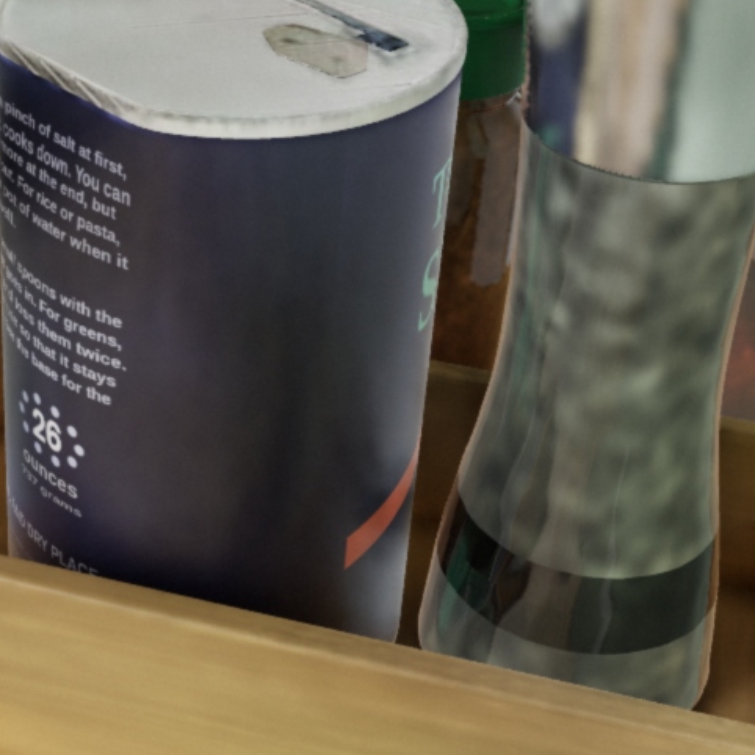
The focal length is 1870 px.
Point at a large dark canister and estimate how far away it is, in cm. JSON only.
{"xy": [171, 101], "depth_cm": 30.9}
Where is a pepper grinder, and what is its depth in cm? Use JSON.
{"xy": [627, 376], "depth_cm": 34.0}
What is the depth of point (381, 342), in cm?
33.9
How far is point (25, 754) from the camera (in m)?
0.374
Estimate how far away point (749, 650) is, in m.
0.402
